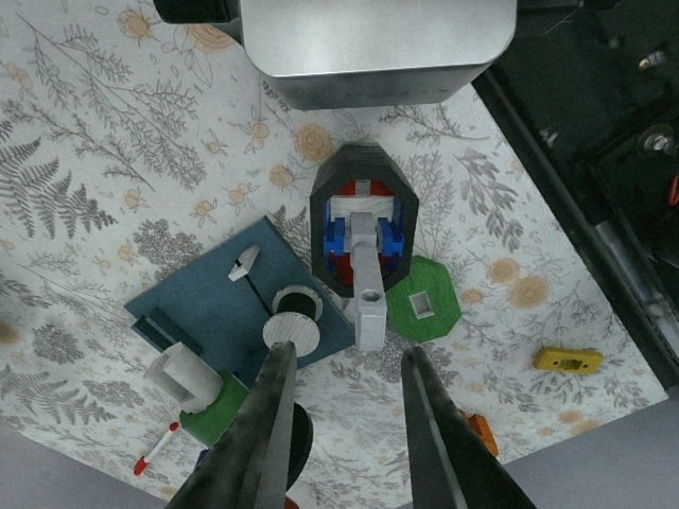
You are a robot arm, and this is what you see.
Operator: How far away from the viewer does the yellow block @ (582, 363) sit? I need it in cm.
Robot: 35.3
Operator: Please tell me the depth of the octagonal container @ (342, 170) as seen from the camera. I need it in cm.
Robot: 19.0
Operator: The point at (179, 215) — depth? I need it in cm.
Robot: 29.2
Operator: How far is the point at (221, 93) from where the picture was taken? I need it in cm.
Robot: 24.4
